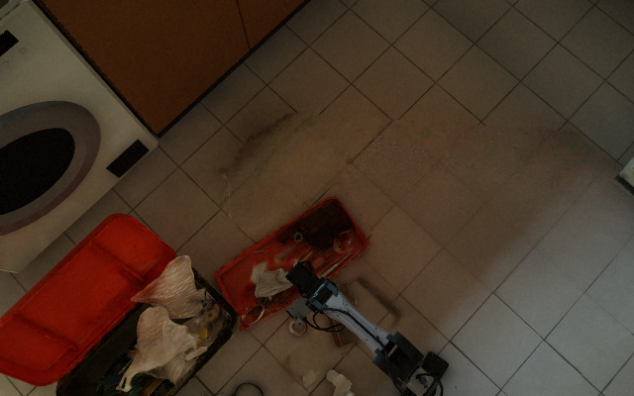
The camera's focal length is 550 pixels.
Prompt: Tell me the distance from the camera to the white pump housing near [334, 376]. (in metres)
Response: 1.60

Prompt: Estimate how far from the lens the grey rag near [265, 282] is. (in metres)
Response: 1.66

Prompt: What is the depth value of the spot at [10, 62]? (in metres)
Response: 1.06

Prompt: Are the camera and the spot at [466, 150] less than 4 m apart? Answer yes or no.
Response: yes

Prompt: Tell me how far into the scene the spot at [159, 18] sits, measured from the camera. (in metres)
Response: 1.30

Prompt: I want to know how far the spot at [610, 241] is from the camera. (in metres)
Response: 1.72

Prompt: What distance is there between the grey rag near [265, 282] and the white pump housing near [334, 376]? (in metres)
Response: 0.34

